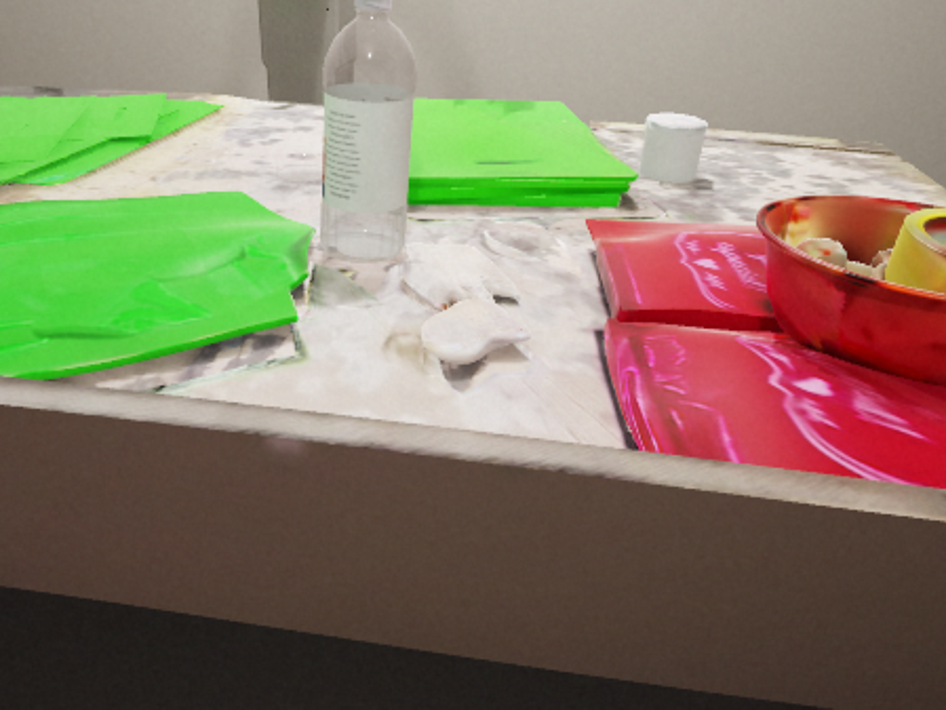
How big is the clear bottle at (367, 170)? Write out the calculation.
True size: about 22.0 cm
Edge pixels: (366, 263), (370, 10)
Apparent size = sqrt((370 - 366)^2 + (263 - 10)^2) = 253 px
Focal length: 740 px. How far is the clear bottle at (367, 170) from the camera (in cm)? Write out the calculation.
Distance from the camera = focal length * true size / apparent size = 740 * 22.0 / 253 = 64.3 cm
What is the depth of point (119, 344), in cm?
51.6
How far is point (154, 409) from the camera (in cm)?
31.4
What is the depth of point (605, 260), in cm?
67.8
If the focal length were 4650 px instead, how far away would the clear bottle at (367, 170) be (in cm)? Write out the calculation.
Distance from the camera = focal length * true size / apparent size = 4650 * 22.0 / 253 = 404.3 cm
